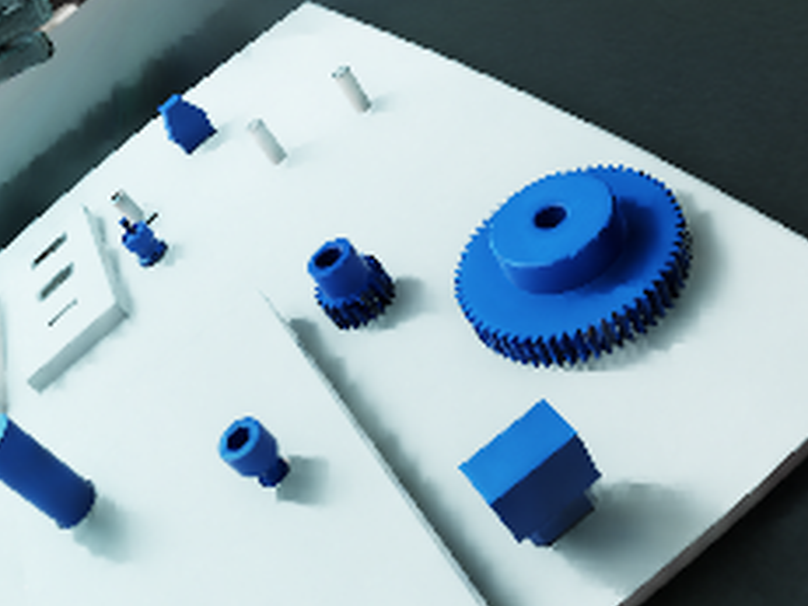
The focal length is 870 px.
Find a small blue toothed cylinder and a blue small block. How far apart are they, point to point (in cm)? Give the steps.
Small blue toothed cylinder: pixel (344, 267), depth ≈ 23.8 cm
Blue small block: pixel (550, 478), depth ≈ 15.9 cm
Difference in the image plane ≈ 6.3 cm
Depth difference = 23.8 - 15.9 = 7.9 cm
Straight-line distance = √(difference in the image plane² + depth difference²) = √(6.3² + 7.9²) = 10.1 cm
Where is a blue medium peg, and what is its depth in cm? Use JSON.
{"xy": [8, 439], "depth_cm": 22.0}
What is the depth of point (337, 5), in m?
0.442
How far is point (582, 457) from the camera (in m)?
0.159
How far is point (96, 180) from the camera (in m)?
0.442
